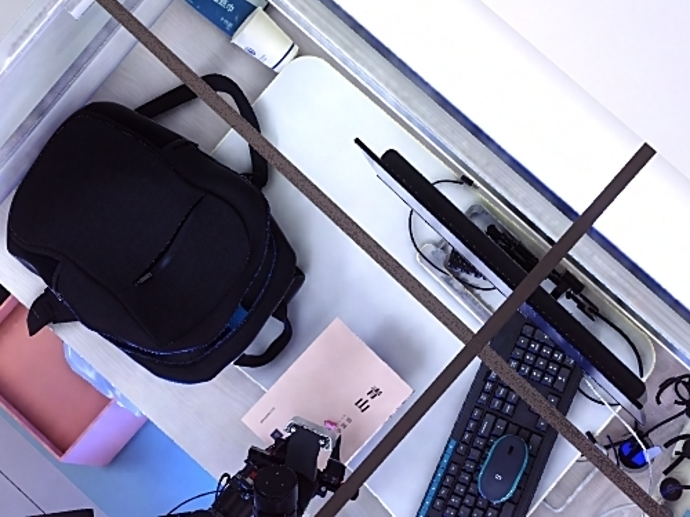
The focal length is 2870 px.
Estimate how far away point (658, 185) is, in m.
2.505
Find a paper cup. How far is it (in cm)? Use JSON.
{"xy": [257, 39], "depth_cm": 443.8}
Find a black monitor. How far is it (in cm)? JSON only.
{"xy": [445, 224], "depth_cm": 396.7}
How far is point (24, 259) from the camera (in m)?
4.451
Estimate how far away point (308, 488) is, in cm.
412.5
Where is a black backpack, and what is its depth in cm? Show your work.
Position in the image: (174, 210)
Edge pixels: (114, 102), (187, 384)
Span in the image = √((187 − 114)² + (384 − 102)²) = 291 px
Real span ≈ 46.4 cm
Depth = focal length × real span / span in the image = 2870 × 46.4 / 291 = 457.6 cm
